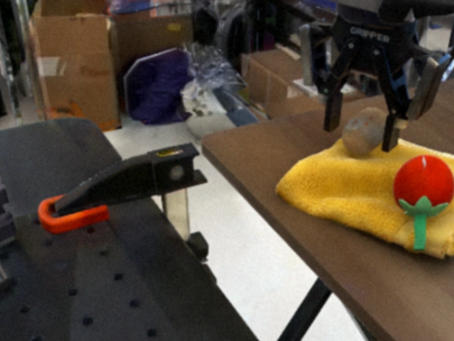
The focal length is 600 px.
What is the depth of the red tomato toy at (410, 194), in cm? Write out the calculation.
Actual size: about 4.6 cm
Edge pixels: (393, 185), (441, 211)
Apparent size = sqrt((441 - 393)^2 + (211 - 185)^2) = 55 px
Distance from the camera = focal length * actual size / apparent size = 600 * 4.6 / 55 = 50.2 cm
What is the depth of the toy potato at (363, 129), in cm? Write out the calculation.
Actual size: about 4.6 cm
Edge pixels: (359, 153), (367, 108)
Apparent size = sqrt((367 - 359)^2 + (153 - 108)^2) = 46 px
Distance from the camera = focal length * actual size / apparent size = 600 * 4.6 / 46 = 60.0 cm
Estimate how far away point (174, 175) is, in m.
0.41
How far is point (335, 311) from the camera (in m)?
1.44
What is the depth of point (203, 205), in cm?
176.8
